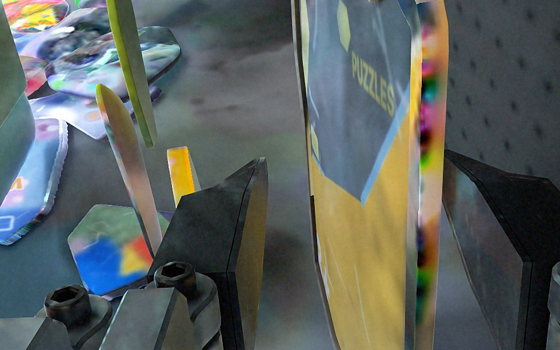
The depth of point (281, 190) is 45cm.
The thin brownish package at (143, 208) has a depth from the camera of 33cm.
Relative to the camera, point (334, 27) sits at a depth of 18cm.
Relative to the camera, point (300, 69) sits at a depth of 25cm.
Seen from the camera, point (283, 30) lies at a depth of 68cm.
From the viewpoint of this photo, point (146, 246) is 40cm away.
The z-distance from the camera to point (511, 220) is 9cm.
